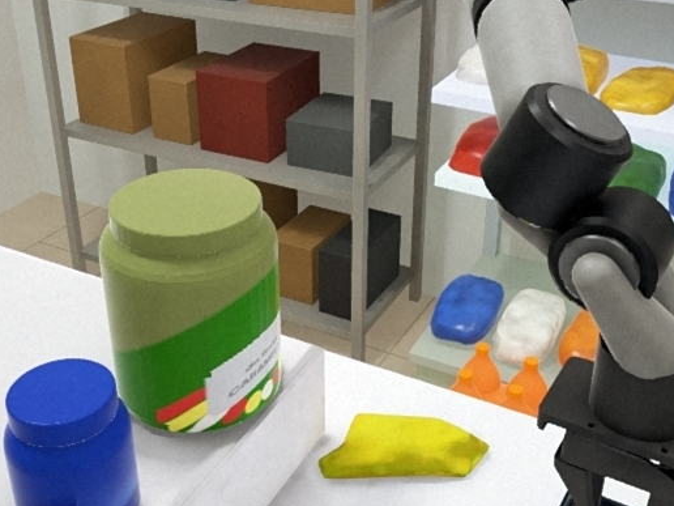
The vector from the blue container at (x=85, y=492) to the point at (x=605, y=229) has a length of 31 centimetres.
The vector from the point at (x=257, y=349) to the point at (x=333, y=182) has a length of 170 centimetres.
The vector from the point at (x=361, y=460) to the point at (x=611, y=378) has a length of 25 centimetres.
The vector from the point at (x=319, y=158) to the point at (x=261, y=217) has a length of 174 centimetres.
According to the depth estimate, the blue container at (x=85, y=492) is 49 centimetres from the camera.
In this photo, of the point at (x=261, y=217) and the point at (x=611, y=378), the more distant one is the point at (x=261, y=217).
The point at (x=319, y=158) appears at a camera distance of 231 centimetres.
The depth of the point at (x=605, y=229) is 46 centimetres.
